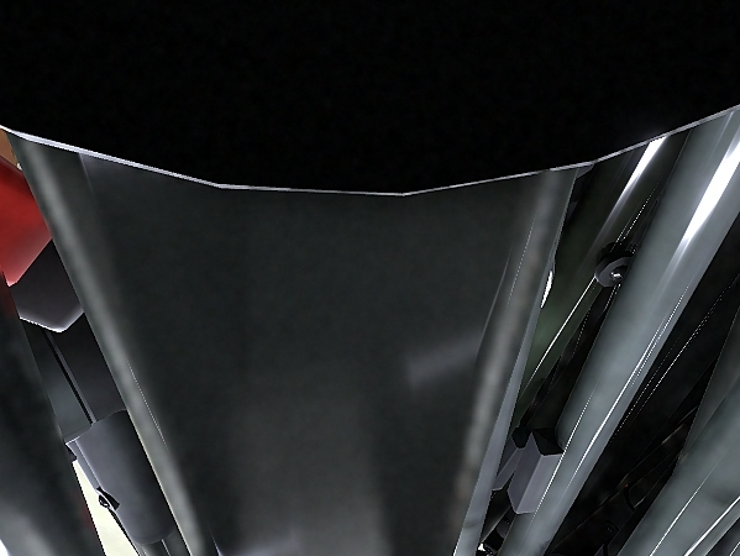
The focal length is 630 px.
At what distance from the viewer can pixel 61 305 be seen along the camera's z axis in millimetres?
169

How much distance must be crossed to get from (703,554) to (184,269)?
0.194 m

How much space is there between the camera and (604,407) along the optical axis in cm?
19.3

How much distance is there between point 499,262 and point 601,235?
0.156 m

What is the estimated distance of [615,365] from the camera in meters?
0.181

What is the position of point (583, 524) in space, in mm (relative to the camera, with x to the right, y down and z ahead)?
(148, 170, 427)

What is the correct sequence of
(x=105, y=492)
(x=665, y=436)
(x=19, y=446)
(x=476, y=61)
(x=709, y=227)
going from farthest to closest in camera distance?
(x=665, y=436)
(x=105, y=492)
(x=709, y=227)
(x=19, y=446)
(x=476, y=61)

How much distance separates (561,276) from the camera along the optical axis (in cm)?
19.2

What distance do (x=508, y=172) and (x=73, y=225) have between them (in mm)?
20

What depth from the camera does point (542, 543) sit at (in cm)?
25.5

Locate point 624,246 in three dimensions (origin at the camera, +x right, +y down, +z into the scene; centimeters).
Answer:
(7.3, -0.9, 18.0)

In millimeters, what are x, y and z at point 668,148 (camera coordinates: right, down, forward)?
(73, -32, 155)

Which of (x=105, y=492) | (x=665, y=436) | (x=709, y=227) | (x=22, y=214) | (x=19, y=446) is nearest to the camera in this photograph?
(x=19, y=446)

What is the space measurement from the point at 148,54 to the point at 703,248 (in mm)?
155

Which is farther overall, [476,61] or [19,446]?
[19,446]

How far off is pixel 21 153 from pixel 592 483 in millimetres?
367

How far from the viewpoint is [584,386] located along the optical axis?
0.640ft

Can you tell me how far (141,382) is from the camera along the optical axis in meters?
0.036

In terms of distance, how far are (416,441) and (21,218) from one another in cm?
11.3

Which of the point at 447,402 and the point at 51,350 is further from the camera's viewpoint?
the point at 51,350

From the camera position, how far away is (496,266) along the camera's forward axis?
33mm

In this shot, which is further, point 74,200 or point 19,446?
point 19,446

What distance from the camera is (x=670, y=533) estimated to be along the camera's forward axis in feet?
0.566
